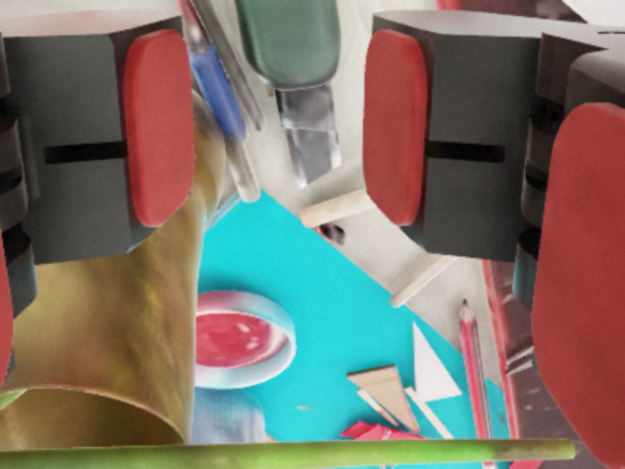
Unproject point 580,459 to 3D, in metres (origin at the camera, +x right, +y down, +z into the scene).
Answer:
(0.145, 0.122, 0.406)

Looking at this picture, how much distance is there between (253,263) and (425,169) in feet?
0.56

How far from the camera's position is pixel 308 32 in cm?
20.8

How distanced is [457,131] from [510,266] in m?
0.18

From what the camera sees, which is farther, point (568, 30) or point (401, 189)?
point (401, 189)

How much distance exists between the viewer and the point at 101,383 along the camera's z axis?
15.3 cm

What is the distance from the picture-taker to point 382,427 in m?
0.37

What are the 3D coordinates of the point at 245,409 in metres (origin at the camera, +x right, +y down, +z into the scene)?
(-0.031, 0.082, 0.348)

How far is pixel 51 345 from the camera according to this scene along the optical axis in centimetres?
15.5

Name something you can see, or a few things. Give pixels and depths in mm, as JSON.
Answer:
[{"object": "red black pencil", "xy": [482, 415], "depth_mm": 367}, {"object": "green utility knife", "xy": [299, 52], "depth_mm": 213}, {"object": "blue pen", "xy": [230, 110], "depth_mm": 237}, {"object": "grey slender rod", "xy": [258, 115], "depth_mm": 243}, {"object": "white paper wedge", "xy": [428, 362], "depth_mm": 341}, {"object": "small cardboard scrap", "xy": [388, 387], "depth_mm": 355}]

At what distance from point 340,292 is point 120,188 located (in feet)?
0.62

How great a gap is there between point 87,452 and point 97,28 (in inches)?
3.63

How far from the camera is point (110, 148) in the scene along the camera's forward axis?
131mm

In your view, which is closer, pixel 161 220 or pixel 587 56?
pixel 587 56

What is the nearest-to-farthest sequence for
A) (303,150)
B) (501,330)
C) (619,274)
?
(619,274) < (303,150) < (501,330)

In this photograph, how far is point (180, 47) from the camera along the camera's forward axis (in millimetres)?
143

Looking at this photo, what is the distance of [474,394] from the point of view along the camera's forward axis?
354 millimetres

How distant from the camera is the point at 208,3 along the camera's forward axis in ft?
0.70
